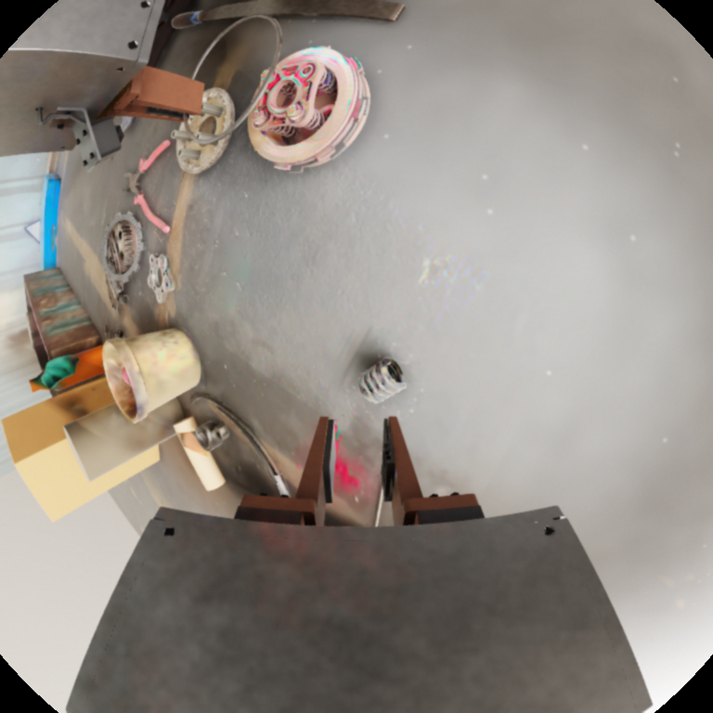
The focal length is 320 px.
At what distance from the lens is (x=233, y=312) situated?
0.330 metres

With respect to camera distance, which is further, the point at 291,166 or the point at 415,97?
the point at 291,166

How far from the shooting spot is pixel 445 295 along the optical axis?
220 millimetres

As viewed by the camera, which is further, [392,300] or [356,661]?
[392,300]

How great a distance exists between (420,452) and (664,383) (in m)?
0.211

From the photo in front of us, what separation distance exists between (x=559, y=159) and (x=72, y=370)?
737mm

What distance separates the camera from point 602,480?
0.631ft

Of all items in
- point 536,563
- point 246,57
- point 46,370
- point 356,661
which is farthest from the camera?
point 46,370

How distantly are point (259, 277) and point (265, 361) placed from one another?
8.8 centimetres

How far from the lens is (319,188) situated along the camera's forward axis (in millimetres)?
240

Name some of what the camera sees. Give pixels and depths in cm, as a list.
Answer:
- clutch pressure plate assembly (311,91): 16.5 cm
- tan pot (158,363): 32.9 cm
- silver star shaped plate (155,258): 37.2 cm
- thin wire ring (255,16): 10.9 cm

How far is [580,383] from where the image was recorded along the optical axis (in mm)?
188

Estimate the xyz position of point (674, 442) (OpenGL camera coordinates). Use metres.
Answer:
(0.247, -0.067, -0.154)

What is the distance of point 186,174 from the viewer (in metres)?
0.312

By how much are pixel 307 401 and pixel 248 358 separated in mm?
86

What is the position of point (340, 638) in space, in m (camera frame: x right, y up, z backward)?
(-0.004, -0.068, -0.056)

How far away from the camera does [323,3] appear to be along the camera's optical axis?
0.542ft

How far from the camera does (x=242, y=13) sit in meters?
0.196
